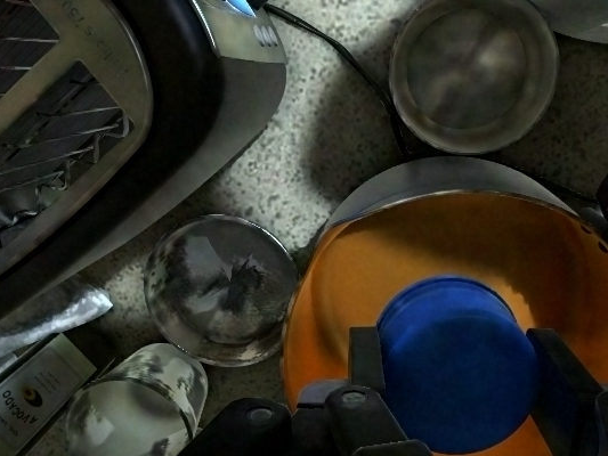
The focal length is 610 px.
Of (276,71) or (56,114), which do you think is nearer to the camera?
(56,114)

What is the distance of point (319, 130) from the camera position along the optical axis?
0.467m

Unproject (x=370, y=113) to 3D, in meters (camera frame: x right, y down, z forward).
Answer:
(0.050, -0.087, 0.459)

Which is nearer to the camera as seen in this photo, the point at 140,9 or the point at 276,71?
the point at 140,9

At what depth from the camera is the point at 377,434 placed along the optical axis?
108mm

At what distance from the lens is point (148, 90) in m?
0.282

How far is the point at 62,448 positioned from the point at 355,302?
1.052 feet

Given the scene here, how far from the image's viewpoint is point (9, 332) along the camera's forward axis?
49.6cm

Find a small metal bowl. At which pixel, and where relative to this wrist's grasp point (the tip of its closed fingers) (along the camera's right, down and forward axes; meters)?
(473, 103), offset (0.086, -0.129, 0.277)

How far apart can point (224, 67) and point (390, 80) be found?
155mm

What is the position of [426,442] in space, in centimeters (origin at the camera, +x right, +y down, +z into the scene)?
(3.1, 5.4, 15.2)

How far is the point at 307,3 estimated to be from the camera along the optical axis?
1.455 ft

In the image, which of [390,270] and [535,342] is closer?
[535,342]

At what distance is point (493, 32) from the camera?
1.409 feet

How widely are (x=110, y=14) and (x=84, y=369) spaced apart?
0.318 m

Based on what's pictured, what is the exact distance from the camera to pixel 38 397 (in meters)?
0.443

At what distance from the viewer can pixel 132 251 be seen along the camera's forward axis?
0.517m

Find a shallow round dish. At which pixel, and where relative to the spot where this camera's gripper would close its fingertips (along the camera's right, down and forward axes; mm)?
(209,278), offset (-119, 6, 344)

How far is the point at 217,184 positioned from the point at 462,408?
1.204ft

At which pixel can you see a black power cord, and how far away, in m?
(394,127), 0.426 m
